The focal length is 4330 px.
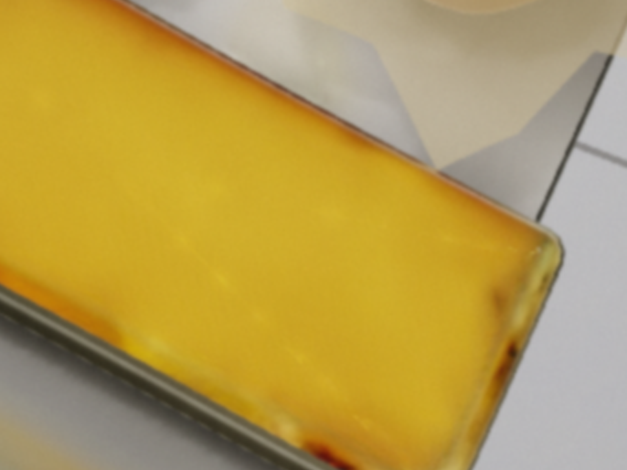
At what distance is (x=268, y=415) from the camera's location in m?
1.41

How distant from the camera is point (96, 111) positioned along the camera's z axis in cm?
142.0

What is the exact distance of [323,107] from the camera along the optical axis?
1472 millimetres

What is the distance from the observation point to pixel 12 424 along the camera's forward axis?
145.1 cm

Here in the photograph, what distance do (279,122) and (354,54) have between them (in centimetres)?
6.1

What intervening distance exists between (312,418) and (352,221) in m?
0.07

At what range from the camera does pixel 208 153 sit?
4.664 feet

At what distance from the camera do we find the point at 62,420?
145.3 centimetres

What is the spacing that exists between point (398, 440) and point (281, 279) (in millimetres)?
65

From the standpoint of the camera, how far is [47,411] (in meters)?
1.45

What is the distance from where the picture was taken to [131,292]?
55.64 inches

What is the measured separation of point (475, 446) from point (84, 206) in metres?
0.15

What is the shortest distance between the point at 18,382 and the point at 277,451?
0.09 m

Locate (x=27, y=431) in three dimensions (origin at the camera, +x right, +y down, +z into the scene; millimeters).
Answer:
(-96, 66, 1451)

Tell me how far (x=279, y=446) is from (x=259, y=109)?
0.11 meters

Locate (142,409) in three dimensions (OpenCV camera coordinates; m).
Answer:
(-0.058, 0.059, 1.455)

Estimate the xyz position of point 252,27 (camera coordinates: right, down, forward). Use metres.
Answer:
(-0.021, -0.071, 1.472)

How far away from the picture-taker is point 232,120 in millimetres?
1424
